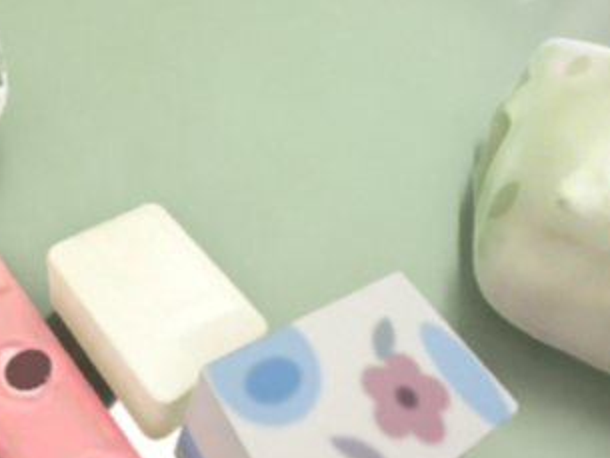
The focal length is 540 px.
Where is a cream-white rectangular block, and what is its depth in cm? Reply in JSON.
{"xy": [153, 347], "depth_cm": 14.4}
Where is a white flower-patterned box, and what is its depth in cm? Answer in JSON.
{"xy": [309, 451], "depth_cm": 10.8}
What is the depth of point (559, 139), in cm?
20.0
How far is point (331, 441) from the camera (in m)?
0.111
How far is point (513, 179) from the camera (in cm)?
20.1
